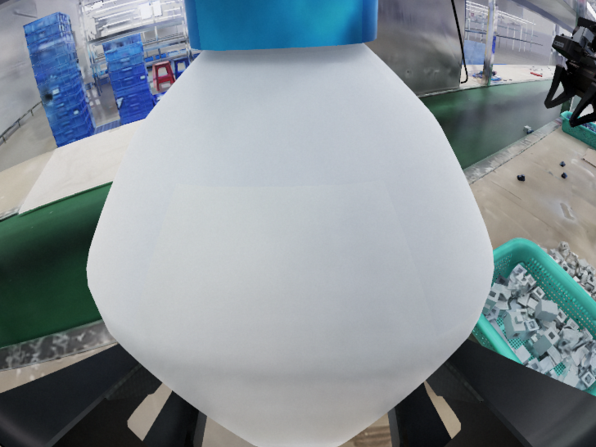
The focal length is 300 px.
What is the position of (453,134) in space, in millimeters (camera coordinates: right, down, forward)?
(414, -224, 687)

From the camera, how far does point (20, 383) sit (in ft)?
0.707

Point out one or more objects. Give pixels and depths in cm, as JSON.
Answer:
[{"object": "white glue bottle", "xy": [374, 245], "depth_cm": 2.6}]

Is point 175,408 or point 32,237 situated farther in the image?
point 32,237

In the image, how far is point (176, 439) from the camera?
0.067m

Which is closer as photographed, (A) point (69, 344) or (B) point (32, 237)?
(A) point (69, 344)

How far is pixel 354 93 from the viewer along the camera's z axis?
0.028 m

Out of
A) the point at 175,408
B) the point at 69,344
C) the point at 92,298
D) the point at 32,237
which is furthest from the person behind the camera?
the point at 32,237

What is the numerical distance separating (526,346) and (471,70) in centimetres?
174.7

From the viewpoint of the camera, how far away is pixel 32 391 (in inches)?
1.29

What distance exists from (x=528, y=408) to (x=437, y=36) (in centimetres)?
116.2

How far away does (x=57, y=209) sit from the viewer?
50.3 centimetres

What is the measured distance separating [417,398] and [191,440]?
0.067 meters

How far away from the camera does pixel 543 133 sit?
27.05 inches

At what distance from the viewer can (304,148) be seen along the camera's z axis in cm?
2.6

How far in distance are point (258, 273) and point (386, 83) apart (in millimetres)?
26

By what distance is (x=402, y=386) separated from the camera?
0.113 feet

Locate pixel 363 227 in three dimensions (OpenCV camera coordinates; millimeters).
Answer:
(6, 0, 26)
